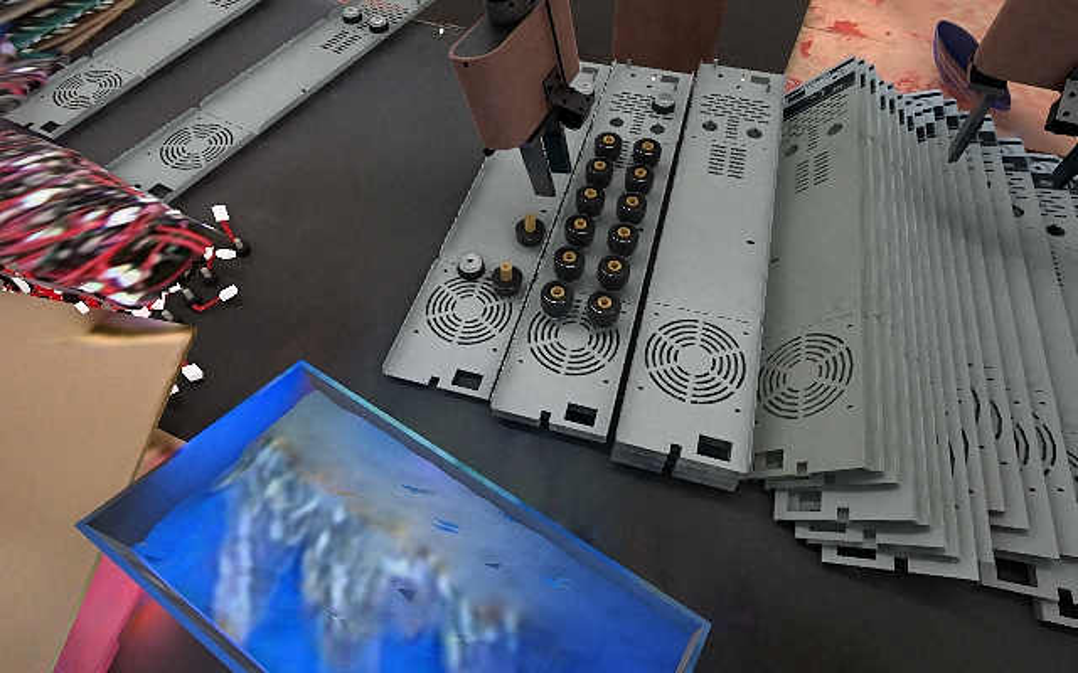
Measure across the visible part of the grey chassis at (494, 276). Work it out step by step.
Physical span ≈ 10.3 cm
Edges: (439, 257), (528, 289)
Apparent span = √((528 - 439)² + (289 - 257)²) = 95 px
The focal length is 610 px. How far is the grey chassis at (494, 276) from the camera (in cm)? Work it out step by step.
Depth = focal length × physical span / apparent span = 610 × 10.3 / 95 = 66.1 cm
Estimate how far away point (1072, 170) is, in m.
0.513
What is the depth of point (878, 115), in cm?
66.9
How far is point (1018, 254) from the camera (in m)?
0.609
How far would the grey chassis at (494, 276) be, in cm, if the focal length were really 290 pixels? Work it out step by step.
Depth = focal length × physical span / apparent span = 290 × 10.3 / 95 = 31.4 cm
